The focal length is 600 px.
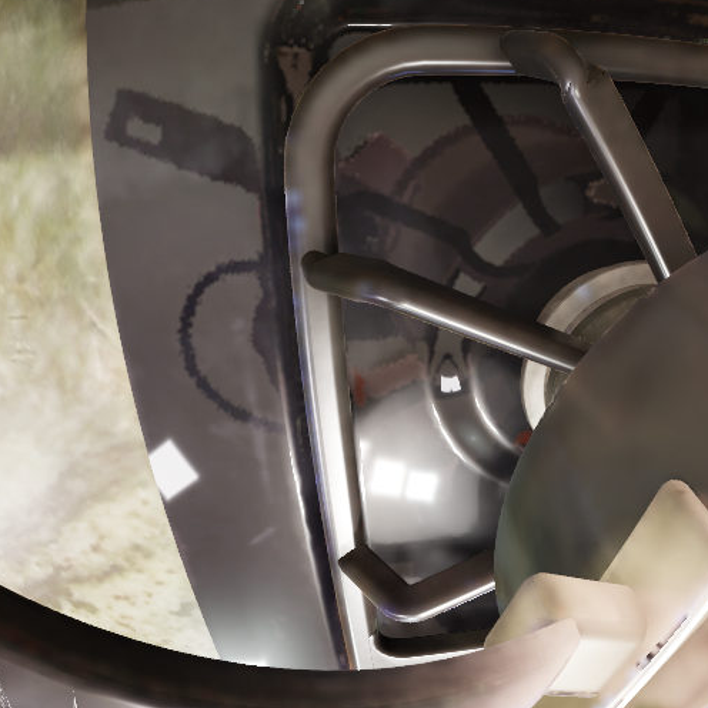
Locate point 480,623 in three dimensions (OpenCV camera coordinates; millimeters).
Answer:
(57, 134, 274)

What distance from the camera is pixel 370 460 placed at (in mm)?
232

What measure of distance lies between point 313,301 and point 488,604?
7.32 inches

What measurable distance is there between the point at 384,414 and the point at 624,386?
5.31 inches

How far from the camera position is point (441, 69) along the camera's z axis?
0.459 feet

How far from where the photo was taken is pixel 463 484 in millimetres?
239

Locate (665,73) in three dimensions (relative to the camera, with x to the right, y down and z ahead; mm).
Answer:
(84, -78, 138)

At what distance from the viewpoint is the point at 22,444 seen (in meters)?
0.221

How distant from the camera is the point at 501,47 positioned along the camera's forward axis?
135 millimetres

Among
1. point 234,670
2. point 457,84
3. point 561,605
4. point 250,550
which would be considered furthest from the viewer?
point 250,550

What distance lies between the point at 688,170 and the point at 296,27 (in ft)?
0.481

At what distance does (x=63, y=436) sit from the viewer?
0.720 ft

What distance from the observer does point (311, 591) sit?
23.9cm

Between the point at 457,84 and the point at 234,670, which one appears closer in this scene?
the point at 234,670

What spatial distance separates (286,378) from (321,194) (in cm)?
7.1

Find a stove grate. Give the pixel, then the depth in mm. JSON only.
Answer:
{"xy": [440, 47], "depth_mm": 136}

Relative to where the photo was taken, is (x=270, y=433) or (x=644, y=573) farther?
(x=270, y=433)

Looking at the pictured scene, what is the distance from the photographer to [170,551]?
242 millimetres
